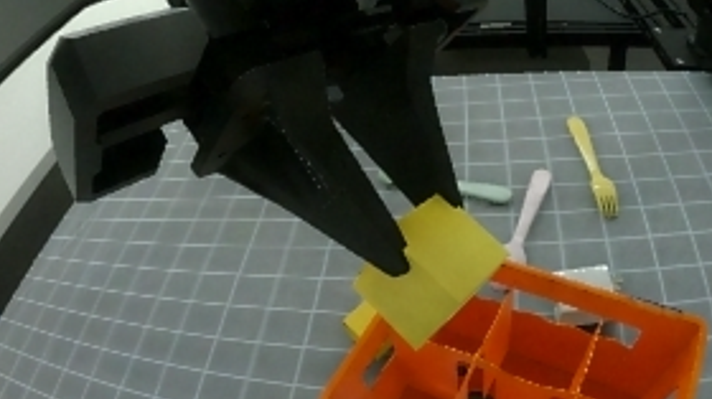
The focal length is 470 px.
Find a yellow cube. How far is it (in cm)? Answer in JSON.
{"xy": [451, 237], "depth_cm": 15.3}
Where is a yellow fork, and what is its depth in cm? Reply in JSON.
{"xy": [575, 123], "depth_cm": 51.7}
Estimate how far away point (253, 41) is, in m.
0.132
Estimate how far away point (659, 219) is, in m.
0.394
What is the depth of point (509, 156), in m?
0.518
